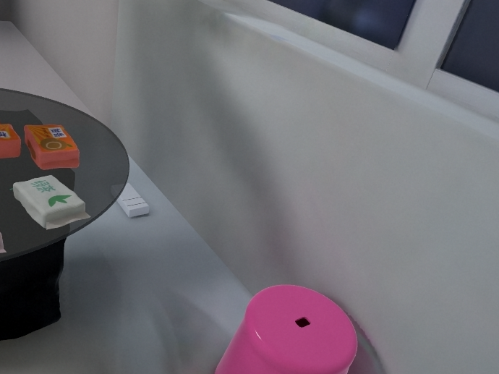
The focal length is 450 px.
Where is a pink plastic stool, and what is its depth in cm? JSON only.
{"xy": [291, 370], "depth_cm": 75.8}
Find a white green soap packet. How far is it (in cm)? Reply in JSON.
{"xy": [58, 205], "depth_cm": 61.6}
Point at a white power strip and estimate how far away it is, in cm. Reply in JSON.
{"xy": [131, 197], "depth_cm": 142.0}
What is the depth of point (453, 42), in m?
0.782
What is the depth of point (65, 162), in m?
0.740
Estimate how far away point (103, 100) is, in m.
1.838
